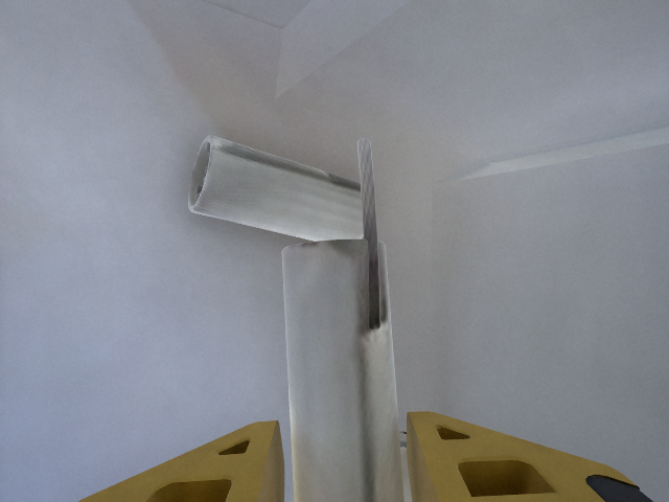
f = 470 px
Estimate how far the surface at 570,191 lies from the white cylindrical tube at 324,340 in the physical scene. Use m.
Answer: ~0.086m
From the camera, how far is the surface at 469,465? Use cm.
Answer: ~6.9cm
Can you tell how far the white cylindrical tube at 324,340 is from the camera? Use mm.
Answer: ~82mm
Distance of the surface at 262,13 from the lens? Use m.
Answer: ~0.137m
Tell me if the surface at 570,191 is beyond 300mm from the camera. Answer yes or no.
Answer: no
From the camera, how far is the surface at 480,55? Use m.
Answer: ~0.105m
